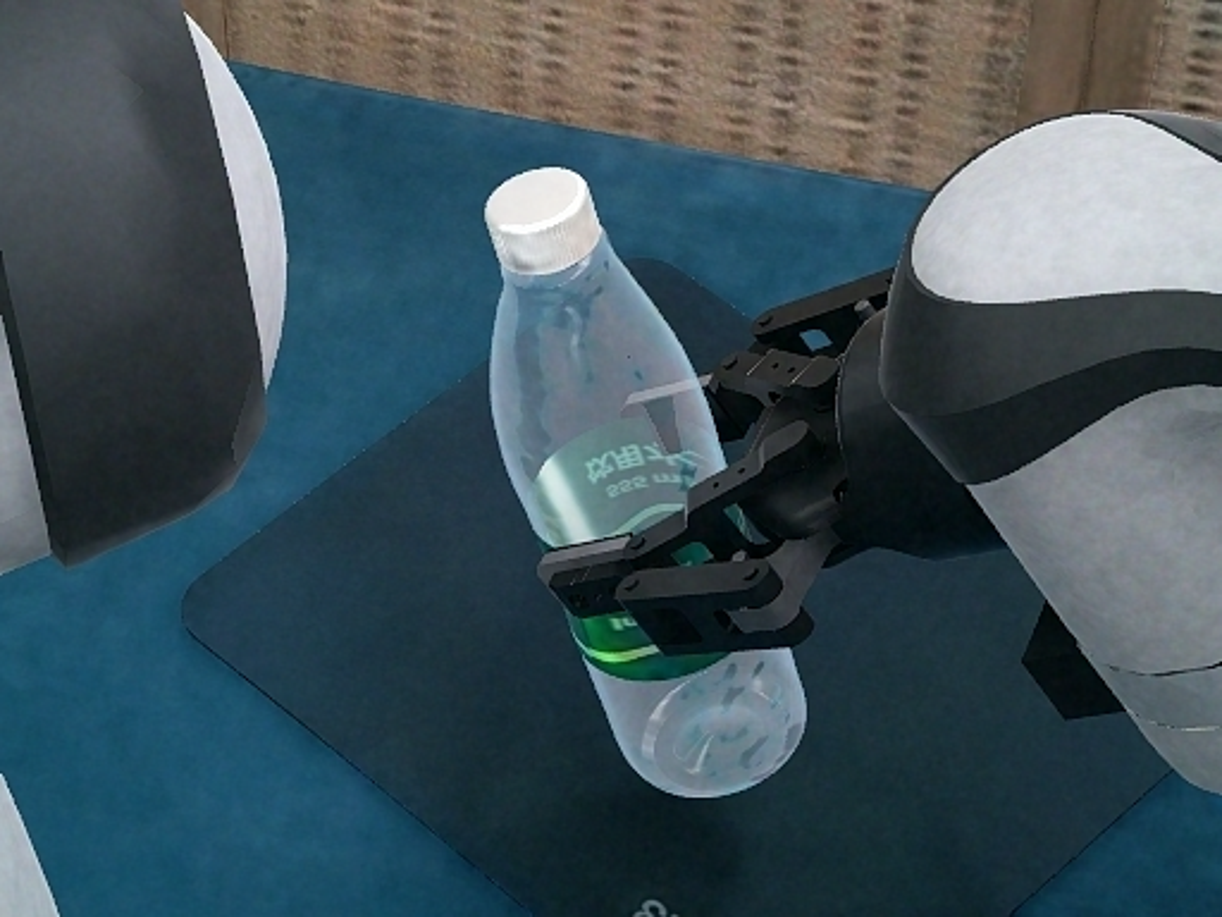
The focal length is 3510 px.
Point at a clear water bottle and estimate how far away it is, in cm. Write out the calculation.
Pixel: (588, 328)
Opposite edges: (496, 427), (684, 356)
Apparent span = √((684 − 496)² + (427 − 356)²) = 201 px
True span ≈ 6.0 cm
Distance from the camera = focal length × true span ÷ apparent span = 3510 × 6.0 ÷ 201 = 104.8 cm
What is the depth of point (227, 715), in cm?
121.8
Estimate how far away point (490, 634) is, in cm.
123.8
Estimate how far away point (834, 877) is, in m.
1.173
